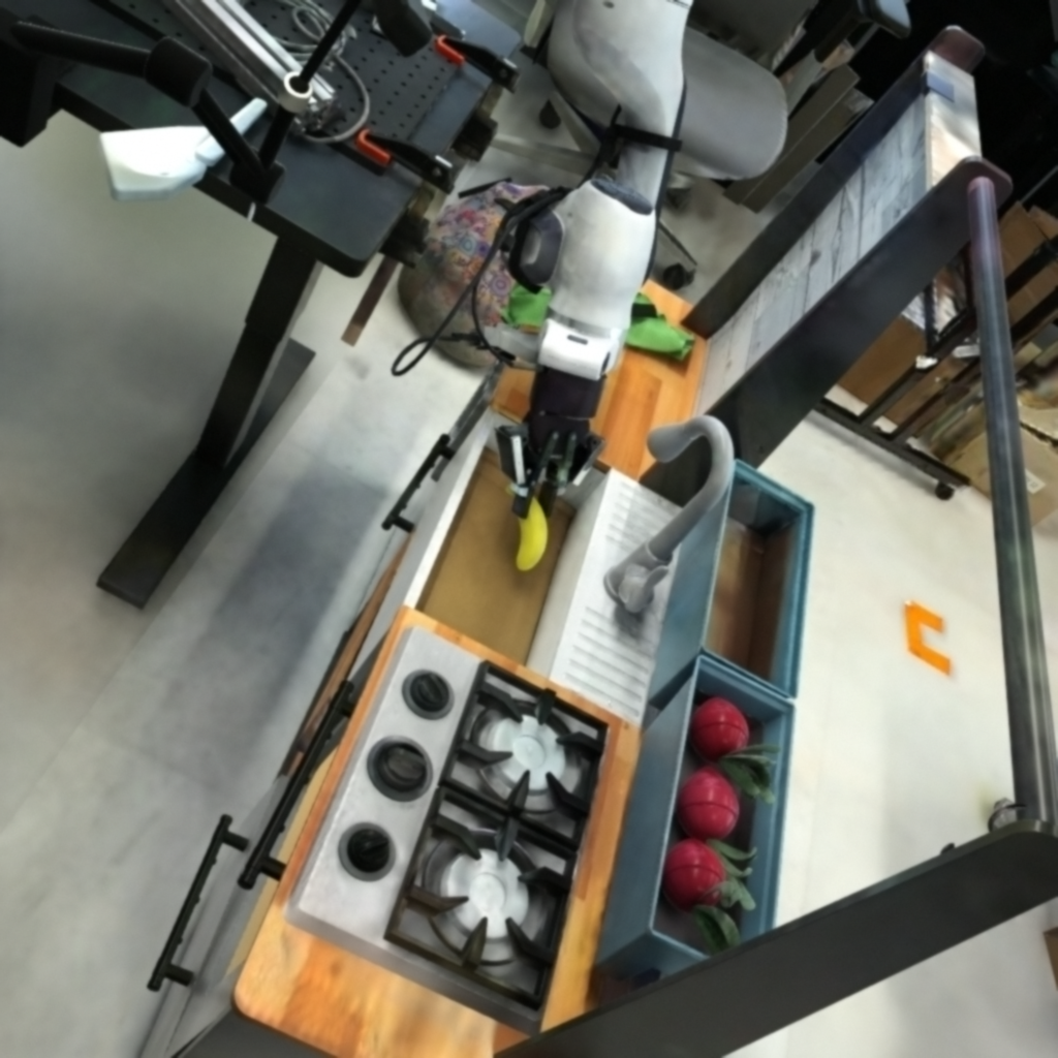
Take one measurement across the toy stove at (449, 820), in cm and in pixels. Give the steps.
Real span ≈ 21.8 cm
Edge pixels: (341, 774), (577, 875)
Apparent span = √((577 − 341)² + (875 − 774)²) = 257 px
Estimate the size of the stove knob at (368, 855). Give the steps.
Real span ≈ 3.4 cm
Edge pixels: (368, 828), (368, 873)
Apparent span = 873 − 828 = 45 px
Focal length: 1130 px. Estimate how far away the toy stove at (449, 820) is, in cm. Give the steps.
Distance = focal length × real span / apparent span = 1130 × 21.8 / 257 = 95.9 cm
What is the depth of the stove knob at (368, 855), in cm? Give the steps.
Distance = focal length × real span / apparent span = 1130 × 3.4 / 45 = 85.4 cm
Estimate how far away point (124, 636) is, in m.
1.550
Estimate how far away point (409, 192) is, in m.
1.193
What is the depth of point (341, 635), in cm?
171.4
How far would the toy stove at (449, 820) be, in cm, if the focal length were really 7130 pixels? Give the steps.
Distance = focal length × real span / apparent span = 7130 × 21.8 / 257 = 604.8 cm
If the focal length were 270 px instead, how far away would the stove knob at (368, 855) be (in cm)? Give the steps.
Distance = focal length × real span / apparent span = 270 × 3.4 / 45 = 20.4 cm
